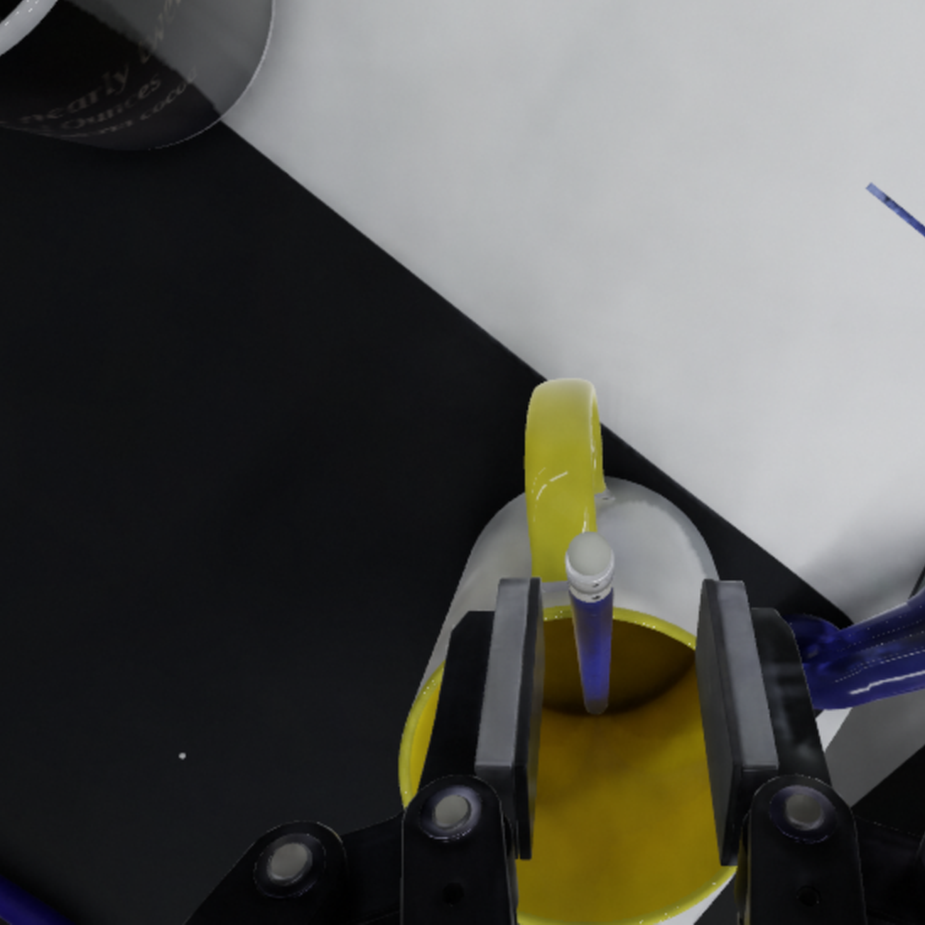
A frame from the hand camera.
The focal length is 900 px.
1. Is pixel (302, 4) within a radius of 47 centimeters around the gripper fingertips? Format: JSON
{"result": true}
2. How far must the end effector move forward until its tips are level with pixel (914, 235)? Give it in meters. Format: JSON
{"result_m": 0.142}
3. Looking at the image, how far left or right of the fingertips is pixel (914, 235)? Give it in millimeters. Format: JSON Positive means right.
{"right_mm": 88}
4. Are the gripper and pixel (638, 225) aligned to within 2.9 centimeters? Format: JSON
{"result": true}
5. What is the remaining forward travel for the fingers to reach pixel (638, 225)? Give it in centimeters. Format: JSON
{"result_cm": 14.4}
